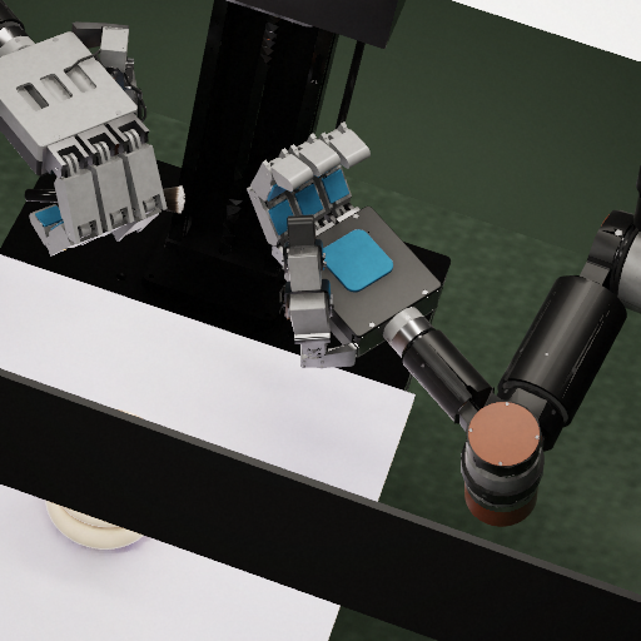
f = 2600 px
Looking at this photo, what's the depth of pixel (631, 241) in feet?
I'd estimate 8.1 ft.
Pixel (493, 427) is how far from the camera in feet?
Looks like 7.7 ft.
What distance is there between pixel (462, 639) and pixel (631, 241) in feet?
That's roughly 5.3 ft.
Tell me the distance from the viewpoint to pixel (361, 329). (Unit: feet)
Somewhere near 7.8 ft.
